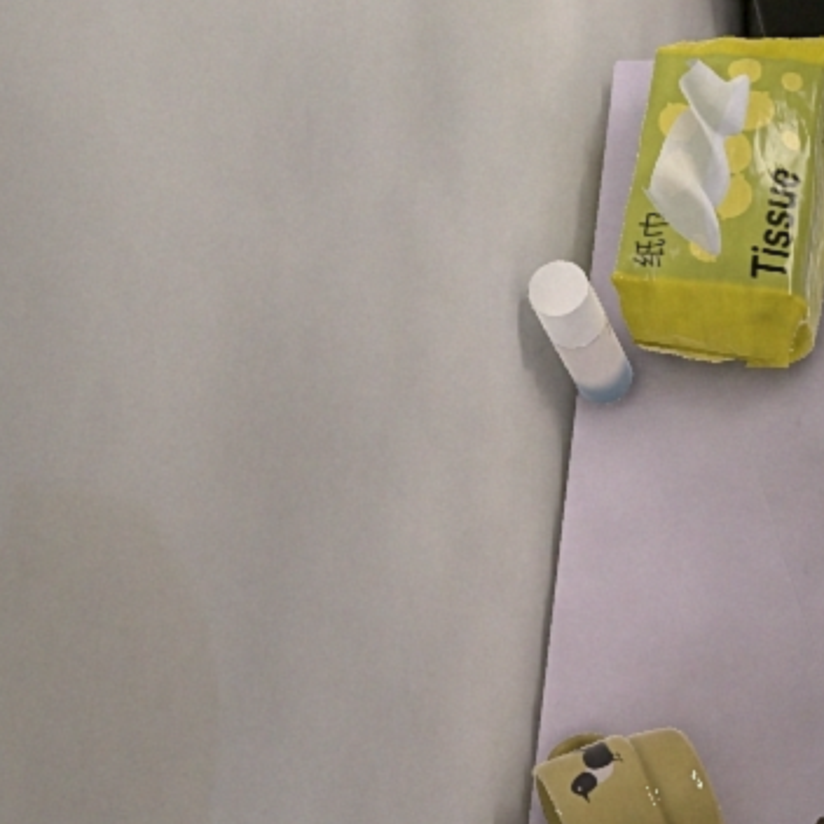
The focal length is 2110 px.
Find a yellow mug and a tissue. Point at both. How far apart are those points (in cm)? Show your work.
Yellow mug: pixel (616, 794), depth ≈ 101.0 cm
Tissue: pixel (710, 115), depth ≈ 110.4 cm
Gap across the image ≈ 34.2 cm
Depth gap = 110.4 − 101.0 = 9.4 cm
Straight-line distance = √(gap across the image² + depth gap²) = √(34.2² + 9.4²) = 35.5 cm
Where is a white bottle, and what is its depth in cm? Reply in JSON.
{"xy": [607, 375], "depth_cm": 115.0}
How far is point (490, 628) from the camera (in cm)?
104.4
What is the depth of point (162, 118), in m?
0.667
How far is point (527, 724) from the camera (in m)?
1.118
